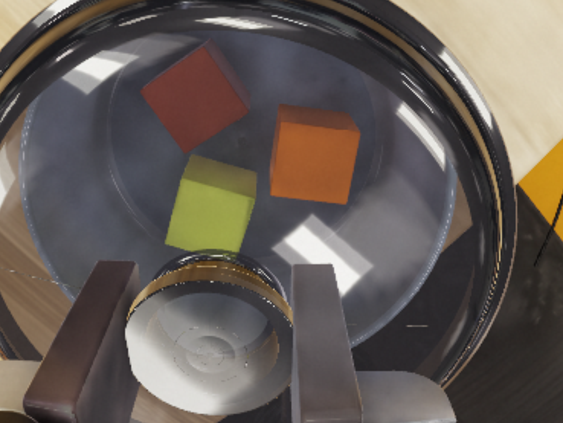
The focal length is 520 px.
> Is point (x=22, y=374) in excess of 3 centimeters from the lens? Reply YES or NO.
YES.
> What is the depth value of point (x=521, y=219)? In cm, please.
About 105.3 centimeters.
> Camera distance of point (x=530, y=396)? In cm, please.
About 128.9 centimeters.
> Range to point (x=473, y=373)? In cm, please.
About 123.3 centimeters.
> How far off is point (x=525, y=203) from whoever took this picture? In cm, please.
About 103.8 centimeters.
